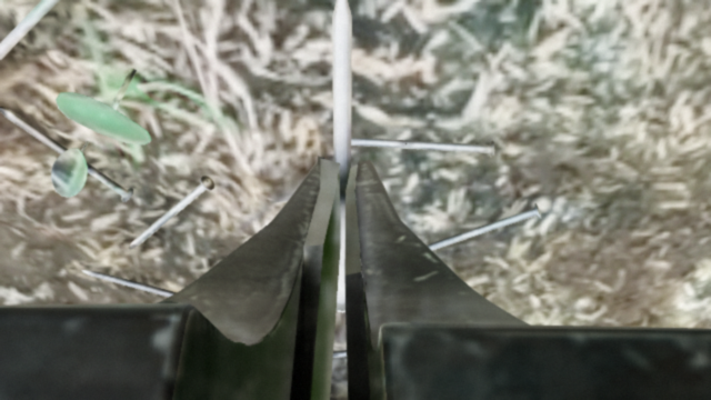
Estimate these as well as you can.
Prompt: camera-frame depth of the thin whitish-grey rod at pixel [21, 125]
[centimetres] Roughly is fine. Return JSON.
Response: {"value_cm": 17}

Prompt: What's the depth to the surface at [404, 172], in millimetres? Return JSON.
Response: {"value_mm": 192}

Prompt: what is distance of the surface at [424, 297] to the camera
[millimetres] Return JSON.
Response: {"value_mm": 80}

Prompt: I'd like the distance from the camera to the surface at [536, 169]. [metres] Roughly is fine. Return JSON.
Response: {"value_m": 0.19}

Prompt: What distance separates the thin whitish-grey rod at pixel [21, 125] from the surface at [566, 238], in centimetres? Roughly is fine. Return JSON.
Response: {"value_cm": 15}

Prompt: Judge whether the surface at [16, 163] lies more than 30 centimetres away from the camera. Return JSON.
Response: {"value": false}

